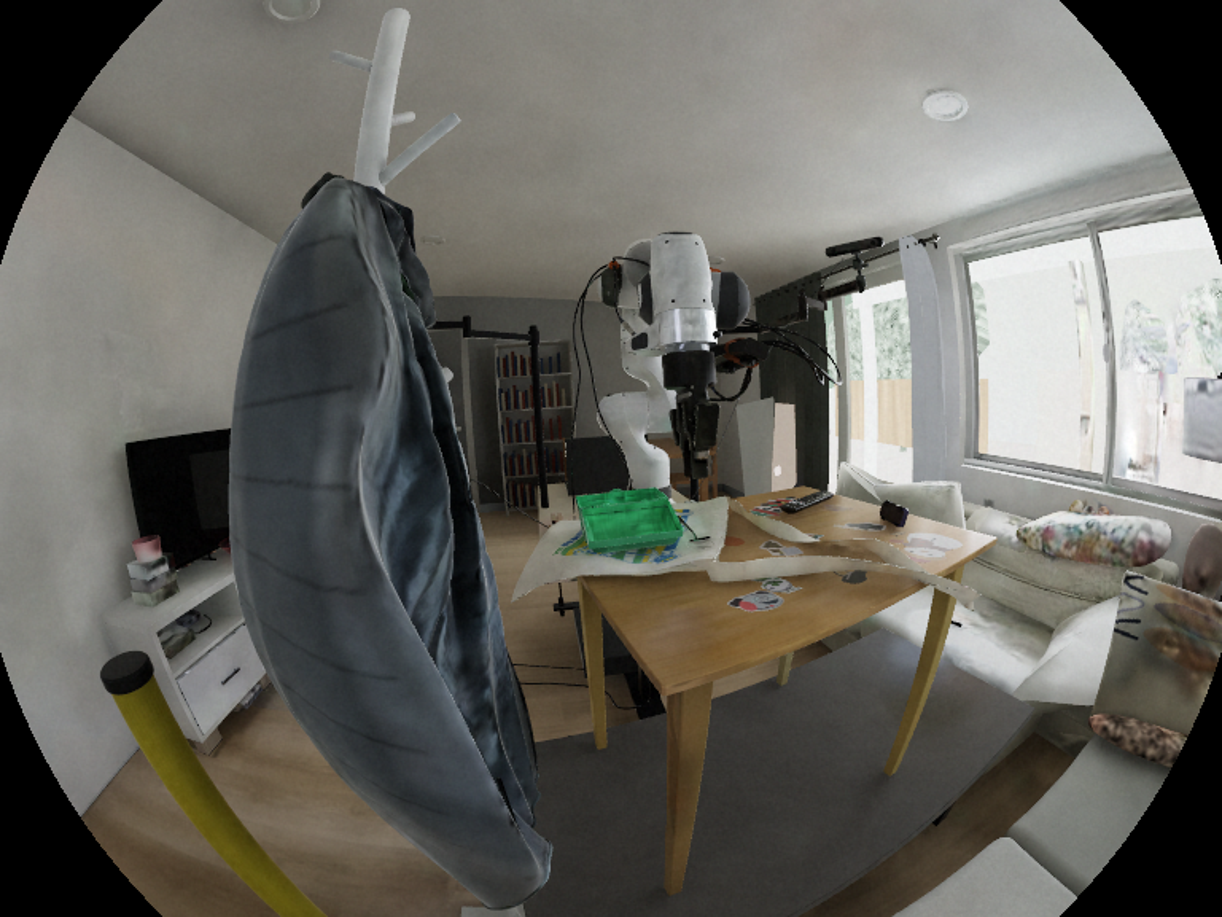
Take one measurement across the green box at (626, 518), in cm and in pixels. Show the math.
Physical size ≈ 14.4 cm
Opposite edges: (580, 525), (674, 512)
Size in pixels = √((674 − 580)² + (525 − 512)²) = 95 px
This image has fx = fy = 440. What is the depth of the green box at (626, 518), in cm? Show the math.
Distance = focal length × physical size ÷ size in pixels = 440 × 14.4 ÷ 95 = 66.7 cm
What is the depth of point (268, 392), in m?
0.269
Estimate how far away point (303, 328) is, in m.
0.259
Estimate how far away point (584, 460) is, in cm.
190.3
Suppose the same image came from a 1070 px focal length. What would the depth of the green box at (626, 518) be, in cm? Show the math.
Distance = focal length × physical size ÷ size in pixels = 1070 × 14.4 ÷ 95 = 162.2 cm
